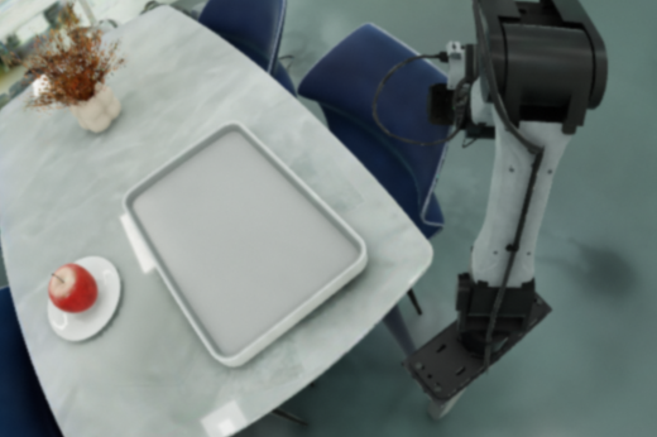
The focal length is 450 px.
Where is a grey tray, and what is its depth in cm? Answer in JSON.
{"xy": [239, 198], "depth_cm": 73.6}
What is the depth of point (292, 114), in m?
0.855
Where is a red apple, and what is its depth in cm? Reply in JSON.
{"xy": [68, 298], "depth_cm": 61.4}
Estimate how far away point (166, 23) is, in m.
1.165
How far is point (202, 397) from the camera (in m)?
0.573
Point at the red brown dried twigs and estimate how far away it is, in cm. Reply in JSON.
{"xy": [89, 83], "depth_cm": 85.2}
